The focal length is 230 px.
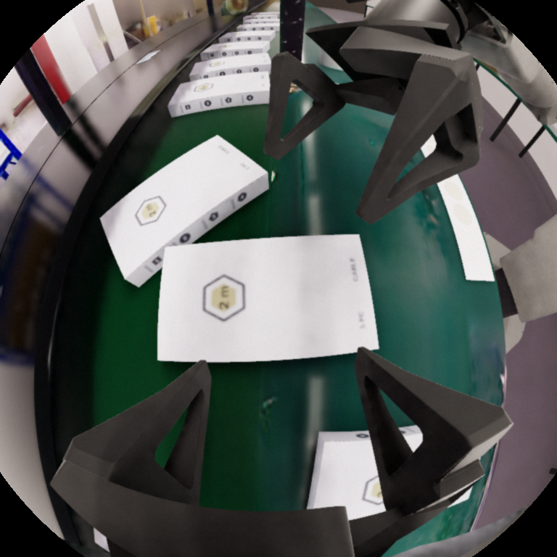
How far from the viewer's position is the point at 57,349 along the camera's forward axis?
20.2 cm

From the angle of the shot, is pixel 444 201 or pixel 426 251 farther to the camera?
pixel 444 201

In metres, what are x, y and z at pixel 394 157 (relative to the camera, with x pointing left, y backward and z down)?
(-0.045, -0.074, -0.047)

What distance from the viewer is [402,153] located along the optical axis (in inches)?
2.85

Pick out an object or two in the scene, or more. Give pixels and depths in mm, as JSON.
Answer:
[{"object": "white box", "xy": [258, 294], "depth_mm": 196}]

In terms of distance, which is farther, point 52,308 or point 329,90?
point 52,308

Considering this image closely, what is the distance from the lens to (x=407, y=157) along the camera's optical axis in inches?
2.96

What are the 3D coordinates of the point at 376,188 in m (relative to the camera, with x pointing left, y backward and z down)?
(-0.040, -0.086, -0.037)

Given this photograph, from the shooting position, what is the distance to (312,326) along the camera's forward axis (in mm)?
187

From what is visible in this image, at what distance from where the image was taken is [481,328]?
209 mm

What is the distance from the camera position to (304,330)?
0.609 feet

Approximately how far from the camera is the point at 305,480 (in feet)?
0.538

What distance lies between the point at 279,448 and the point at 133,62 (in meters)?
1.308

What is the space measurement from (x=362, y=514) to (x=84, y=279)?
0.410m

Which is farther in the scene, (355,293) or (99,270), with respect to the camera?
(99,270)

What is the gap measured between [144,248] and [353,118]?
0.384 meters

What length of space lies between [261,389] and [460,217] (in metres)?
0.342

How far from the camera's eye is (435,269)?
0.234 m
